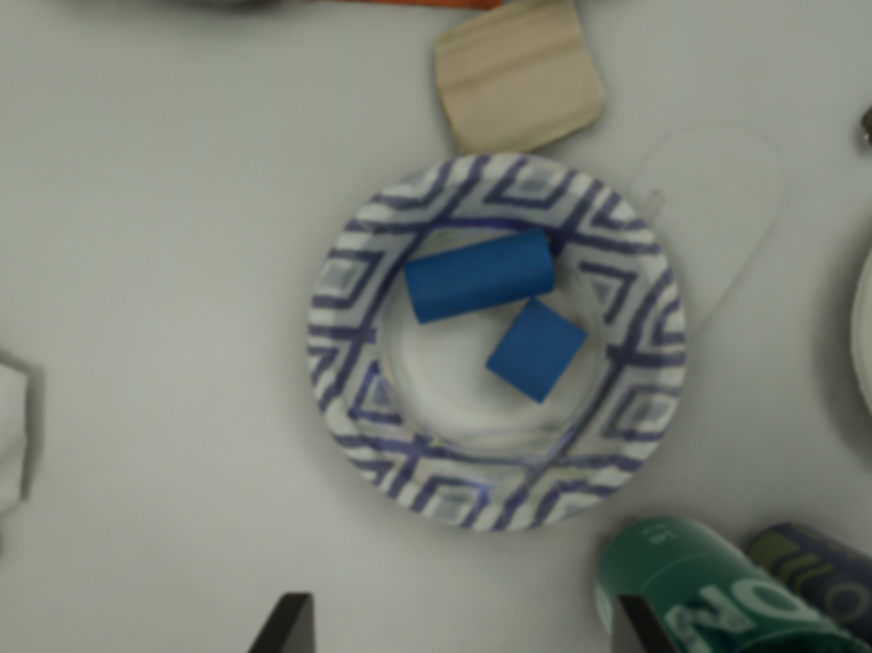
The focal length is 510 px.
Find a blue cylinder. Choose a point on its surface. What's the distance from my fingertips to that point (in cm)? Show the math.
Where the fingertips would meet: pixel (465, 621), depth ≈ 11.6 cm
Blue cylinder: pixel (511, 265), depth ≈ 20.6 cm
Forward = object depth − fingertip depth = 20.6 − 11.6 = 9.0 cm
Right of the fingertips ≈ 1.9 cm
Down from the fingertips ≈ -9.7 cm
Total distance = √(forward² + right² + down²) = √(9.0² + 1.9² + (-9.7)²) = 13.4 cm
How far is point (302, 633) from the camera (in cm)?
10.1
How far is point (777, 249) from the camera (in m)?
0.239
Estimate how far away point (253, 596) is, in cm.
24.1
